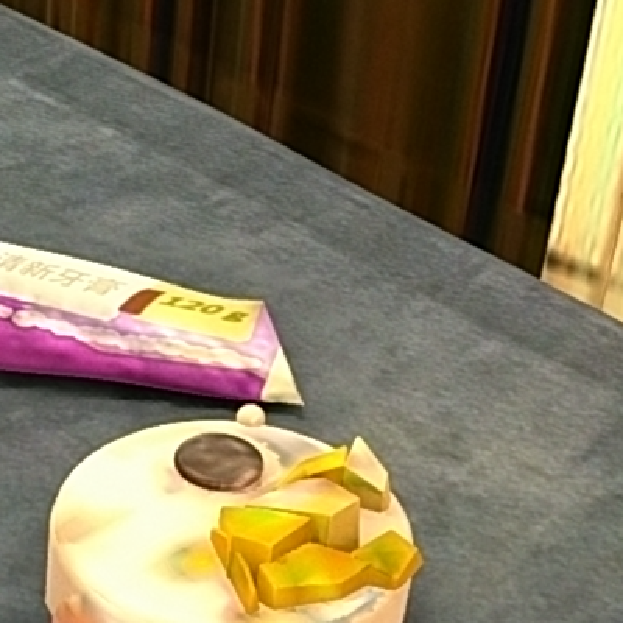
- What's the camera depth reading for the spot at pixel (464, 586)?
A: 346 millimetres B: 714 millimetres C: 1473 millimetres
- A
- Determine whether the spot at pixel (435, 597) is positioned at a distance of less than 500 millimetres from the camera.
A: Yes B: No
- A
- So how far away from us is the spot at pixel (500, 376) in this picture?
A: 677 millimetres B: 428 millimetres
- B
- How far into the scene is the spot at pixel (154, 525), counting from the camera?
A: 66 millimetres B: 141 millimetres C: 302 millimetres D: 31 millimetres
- C
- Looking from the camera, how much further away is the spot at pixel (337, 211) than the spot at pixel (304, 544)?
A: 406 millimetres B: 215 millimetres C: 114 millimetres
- B
